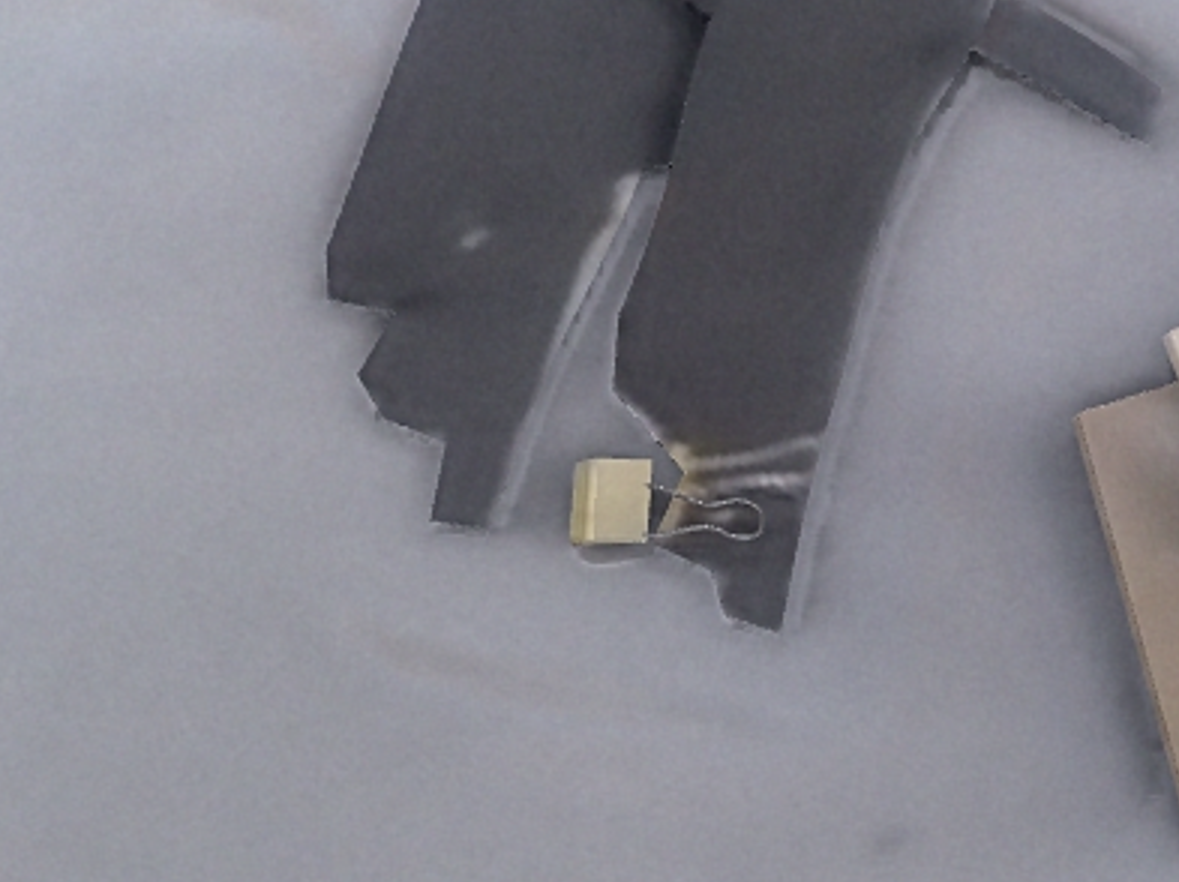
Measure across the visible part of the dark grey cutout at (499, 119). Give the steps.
Physical size ≈ 8.8 cm
Opposite edges: (390, 79), (641, 173)
Size in pixels = √((641 − 390)² + (173 − 79)²) = 268 px
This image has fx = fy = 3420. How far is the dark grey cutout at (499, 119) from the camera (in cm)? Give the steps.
Distance from the camera = focal length × physical size / size in pixels = 3420 × 8.8 / 268 = 112.3 cm
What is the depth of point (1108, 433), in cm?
112.4
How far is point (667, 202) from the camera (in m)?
1.13
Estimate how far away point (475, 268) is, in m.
1.11
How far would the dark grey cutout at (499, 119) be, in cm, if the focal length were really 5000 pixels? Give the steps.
Distance from the camera = focal length × physical size / size in pixels = 5000 × 8.8 / 268 = 164.2 cm
